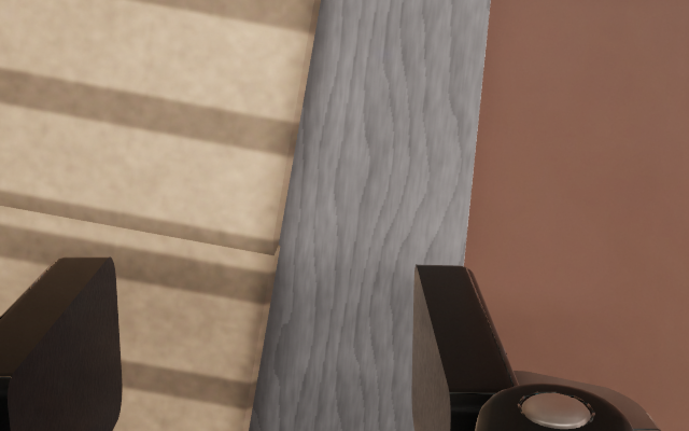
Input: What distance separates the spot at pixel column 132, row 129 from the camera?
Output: 17.5 centimetres
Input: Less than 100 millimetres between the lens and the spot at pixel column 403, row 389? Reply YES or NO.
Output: NO
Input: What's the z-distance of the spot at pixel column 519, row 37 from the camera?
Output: 26.3 centimetres
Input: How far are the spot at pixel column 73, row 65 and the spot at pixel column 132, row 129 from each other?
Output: 1.8 centimetres
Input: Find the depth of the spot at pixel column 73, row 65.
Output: 17.2 centimetres
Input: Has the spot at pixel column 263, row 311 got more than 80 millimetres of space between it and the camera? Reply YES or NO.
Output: YES
